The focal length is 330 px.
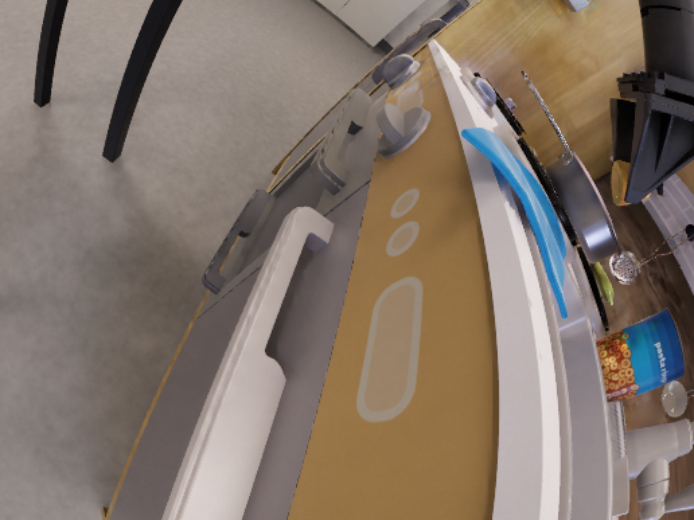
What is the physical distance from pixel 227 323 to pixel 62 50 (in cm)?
99.6

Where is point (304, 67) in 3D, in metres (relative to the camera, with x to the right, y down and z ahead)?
(-0.194, -0.970, 1.439)

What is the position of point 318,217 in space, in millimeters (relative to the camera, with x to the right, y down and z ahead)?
(-22, -32, 243)

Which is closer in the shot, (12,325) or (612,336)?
(612,336)

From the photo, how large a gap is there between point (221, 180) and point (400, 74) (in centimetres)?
58.4

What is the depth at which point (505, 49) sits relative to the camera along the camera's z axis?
37.6cm

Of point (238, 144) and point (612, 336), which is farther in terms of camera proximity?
point (238, 144)

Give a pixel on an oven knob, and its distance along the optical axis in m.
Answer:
[412, 120], 0.232 m

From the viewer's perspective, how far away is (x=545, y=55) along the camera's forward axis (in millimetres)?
364

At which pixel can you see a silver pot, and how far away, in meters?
[593, 226], 0.188 meters

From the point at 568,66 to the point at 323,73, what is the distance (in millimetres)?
1463

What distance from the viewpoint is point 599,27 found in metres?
0.299

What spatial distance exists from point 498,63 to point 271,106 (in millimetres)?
903

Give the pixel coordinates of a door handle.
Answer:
(223,468)

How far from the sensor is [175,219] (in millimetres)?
657

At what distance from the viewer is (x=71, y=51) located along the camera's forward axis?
56.7 centimetres

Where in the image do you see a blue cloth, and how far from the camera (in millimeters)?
(472, 136), 117 millimeters

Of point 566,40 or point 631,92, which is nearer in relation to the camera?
point 631,92

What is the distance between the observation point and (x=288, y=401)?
0.499 feet

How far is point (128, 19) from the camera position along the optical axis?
2.499 feet

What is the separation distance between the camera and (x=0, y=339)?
306mm
